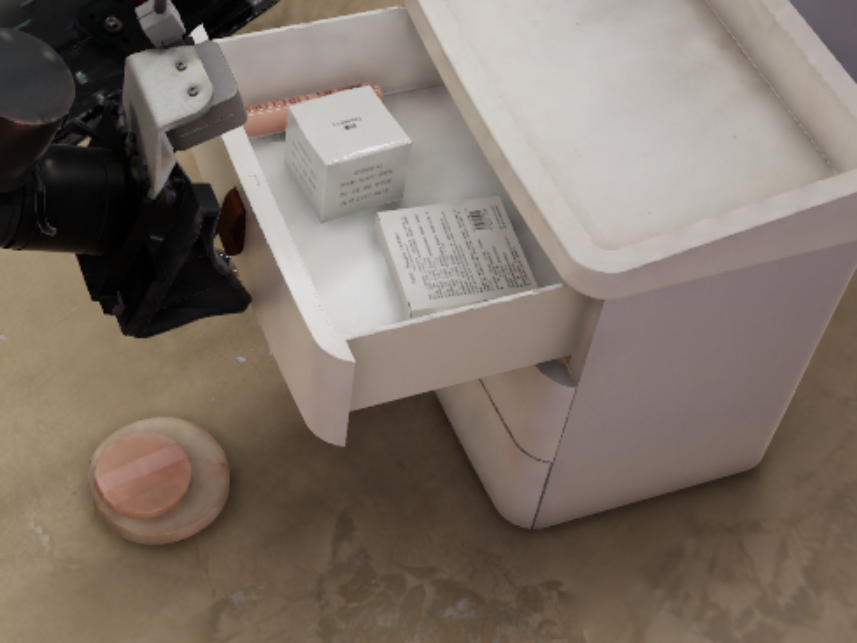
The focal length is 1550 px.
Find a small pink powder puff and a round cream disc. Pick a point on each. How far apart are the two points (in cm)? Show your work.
Small pink powder puff: pixel (137, 487), depth ≈ 96.6 cm
Round cream disc: pixel (214, 479), depth ≈ 98.4 cm
Difference across the image ≈ 4.7 cm
Depth difference = 98.4 − 96.6 = 1.8 cm
Straight-line distance = √(difference across the image² + depth difference²) = √(4.7² + 1.8²) = 5.0 cm
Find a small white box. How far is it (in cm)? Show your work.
Position in the image: (349, 155)
Edges: (330, 94), (366, 210)
Size in pixels = √((366 − 330)² + (210 − 94)²) = 121 px
True size ≈ 7.3 cm
Distance = focal length × true size ÷ size in pixels = 1550 × 7.3 ÷ 121 = 93.5 cm
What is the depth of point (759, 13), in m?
0.912
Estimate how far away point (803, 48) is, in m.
0.882
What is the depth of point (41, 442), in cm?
101.1
